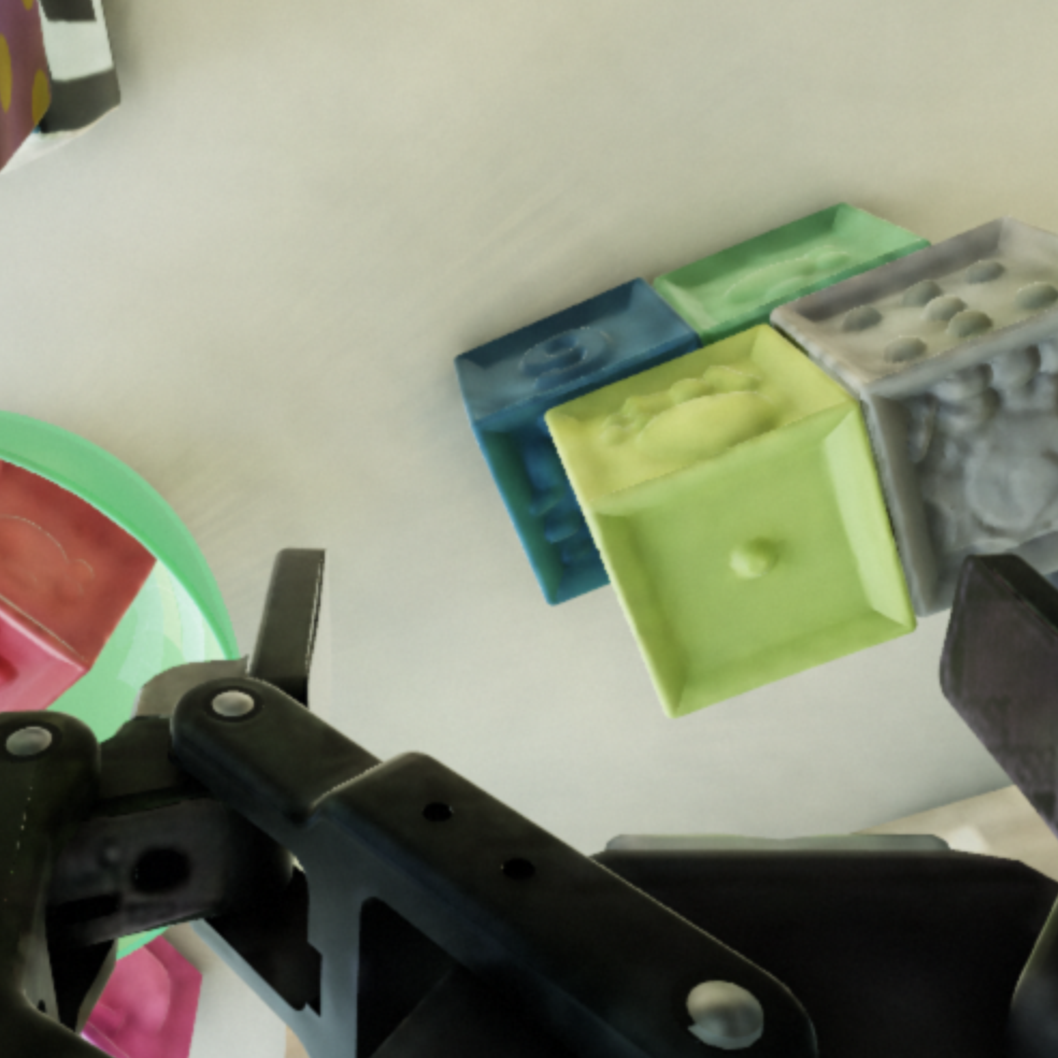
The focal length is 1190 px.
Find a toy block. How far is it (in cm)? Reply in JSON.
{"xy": [790, 555], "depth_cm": 23.5}
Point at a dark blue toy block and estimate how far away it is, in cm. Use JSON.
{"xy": [620, 317], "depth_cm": 30.7}
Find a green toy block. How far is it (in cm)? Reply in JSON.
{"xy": [835, 237], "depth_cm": 30.0}
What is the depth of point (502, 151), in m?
0.302
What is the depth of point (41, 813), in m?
0.102
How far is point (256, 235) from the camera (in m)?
0.308
